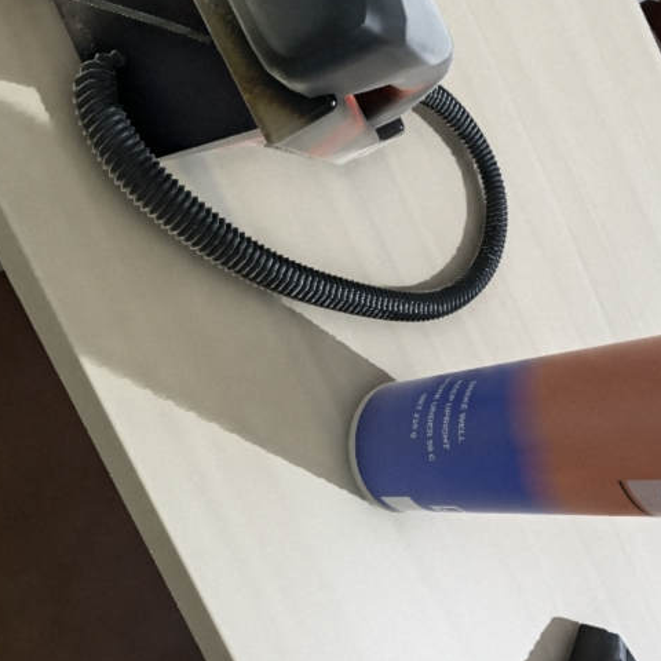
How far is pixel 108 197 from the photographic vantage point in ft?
0.813

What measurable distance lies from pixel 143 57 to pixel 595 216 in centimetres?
33.6

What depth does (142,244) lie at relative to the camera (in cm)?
25.3

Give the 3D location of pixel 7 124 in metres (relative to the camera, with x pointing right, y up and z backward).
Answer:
(-0.110, 0.070, -0.230)

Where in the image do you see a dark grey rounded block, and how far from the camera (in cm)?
(328, 25), 15.7 cm

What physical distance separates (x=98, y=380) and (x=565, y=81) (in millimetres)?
398

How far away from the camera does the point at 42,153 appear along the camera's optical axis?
23.6cm

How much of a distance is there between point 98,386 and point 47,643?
80.1 cm

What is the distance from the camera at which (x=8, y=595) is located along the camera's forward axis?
88.0cm

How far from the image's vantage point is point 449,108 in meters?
0.354

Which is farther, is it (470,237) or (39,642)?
(39,642)

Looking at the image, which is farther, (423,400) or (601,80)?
(601,80)

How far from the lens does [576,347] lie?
16.37 inches

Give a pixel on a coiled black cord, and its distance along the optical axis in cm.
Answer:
(138, 168), 23.9 cm

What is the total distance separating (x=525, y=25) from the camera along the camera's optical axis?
45.6 cm

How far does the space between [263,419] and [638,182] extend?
389 mm

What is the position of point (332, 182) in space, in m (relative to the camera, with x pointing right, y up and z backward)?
(0.001, 0.070, -0.317)

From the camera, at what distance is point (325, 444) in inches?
11.35

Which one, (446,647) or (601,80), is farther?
(601,80)
